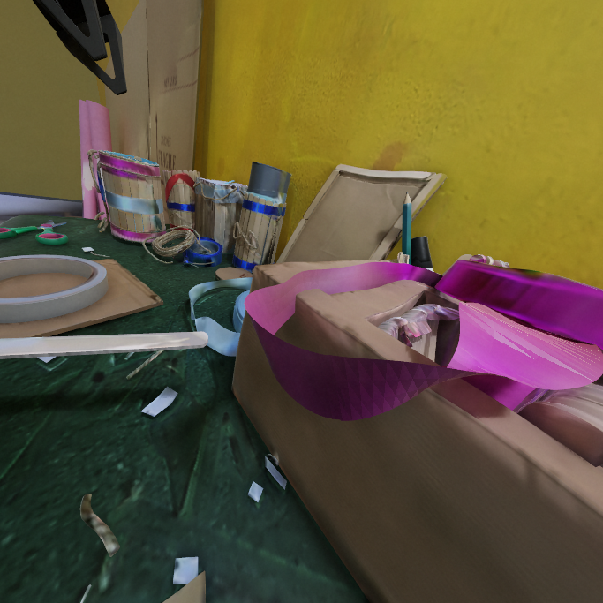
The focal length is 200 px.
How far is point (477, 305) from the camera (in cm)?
6.6
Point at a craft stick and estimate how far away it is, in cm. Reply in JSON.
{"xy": [78, 342], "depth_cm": 8.7}
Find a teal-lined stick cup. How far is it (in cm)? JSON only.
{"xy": [136, 188], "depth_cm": 29.9}
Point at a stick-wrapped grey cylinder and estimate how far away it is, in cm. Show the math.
Location: (260, 237)
Edges: (241, 214), (282, 223)
Size in the image = √((282 - 241)² + (223 - 214)²) = 42 px
Physical size ≈ 6.7 cm
Distance from the camera = focal length · physical size / size in the image = 200 · 6.7 / 42 = 31.9 cm
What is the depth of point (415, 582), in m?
0.066
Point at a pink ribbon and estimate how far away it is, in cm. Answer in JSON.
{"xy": [348, 385], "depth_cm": 4.3}
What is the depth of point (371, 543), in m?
0.077
